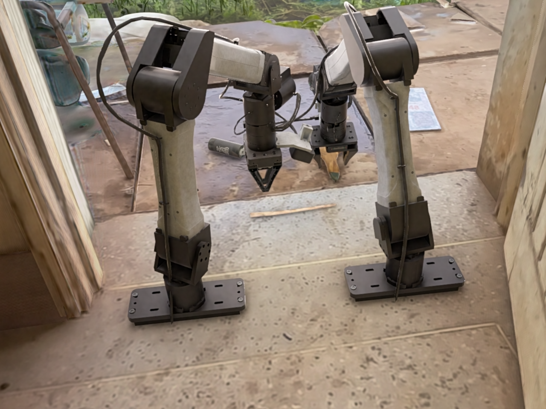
1. depth of the point at 451,137
Answer in m.
1.373
2. Could you estimate how far the dark grey cylinder near 226,150 is from the camera in m?
1.350
3. Looking at this photo, is the metal chair near 42,4 or the point at 216,184 farther from where the picture was taken?
point at 216,184
